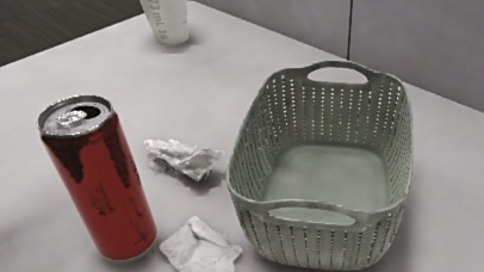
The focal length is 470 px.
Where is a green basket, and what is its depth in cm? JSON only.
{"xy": [320, 206], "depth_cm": 34.1}
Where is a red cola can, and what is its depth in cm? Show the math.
Pixel: (128, 223)
Opposite edges: (65, 99), (143, 256)
Apparent size = √((143 − 65)² + (256 − 99)²) = 175 px
Physical size ≈ 15.1 cm
Distance from the camera = focal length × physical size ÷ apparent size = 470 × 15.1 ÷ 175 = 40.6 cm
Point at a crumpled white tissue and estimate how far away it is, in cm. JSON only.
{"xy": [199, 170], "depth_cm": 49.6}
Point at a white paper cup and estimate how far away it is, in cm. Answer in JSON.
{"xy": [167, 16], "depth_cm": 71.3}
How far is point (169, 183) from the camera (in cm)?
51.0
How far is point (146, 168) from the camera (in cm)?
52.8
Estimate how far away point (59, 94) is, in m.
0.646
